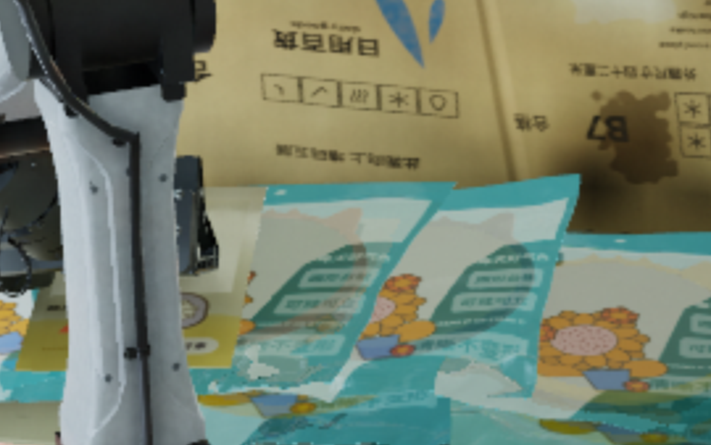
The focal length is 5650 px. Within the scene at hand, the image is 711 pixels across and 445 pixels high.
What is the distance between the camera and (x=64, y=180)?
266.6cm

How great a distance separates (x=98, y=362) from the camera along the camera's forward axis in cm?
268.1

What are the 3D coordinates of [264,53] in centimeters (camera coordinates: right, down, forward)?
(-5.1, -9.5, 317.1)

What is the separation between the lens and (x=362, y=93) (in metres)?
3.173

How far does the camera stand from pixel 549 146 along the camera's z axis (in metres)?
3.172

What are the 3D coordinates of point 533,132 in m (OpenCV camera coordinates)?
(0.100, -0.050, 3.168)

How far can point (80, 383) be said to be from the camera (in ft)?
8.857

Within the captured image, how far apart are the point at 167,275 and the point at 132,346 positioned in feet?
0.124

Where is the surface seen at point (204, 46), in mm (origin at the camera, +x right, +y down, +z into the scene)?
(-71, -82, 2641)

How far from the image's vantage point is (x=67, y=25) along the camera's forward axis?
260.7cm

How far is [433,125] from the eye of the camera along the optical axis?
3.178 meters

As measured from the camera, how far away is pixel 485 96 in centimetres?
315.9

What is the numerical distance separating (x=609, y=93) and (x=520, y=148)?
6.7 cm

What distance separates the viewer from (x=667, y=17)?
3105 millimetres

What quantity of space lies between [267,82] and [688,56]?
24.2 cm
